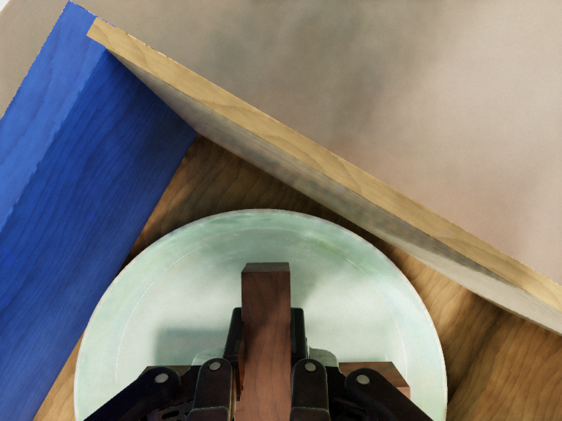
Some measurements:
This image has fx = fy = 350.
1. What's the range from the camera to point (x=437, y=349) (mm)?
Roughly 172 mm.
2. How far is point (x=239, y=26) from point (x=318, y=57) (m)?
About 0.048 m.
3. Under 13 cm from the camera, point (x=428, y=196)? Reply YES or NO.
NO
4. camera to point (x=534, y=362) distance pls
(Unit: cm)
16.0 cm, roughly.
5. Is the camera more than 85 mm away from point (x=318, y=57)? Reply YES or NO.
YES
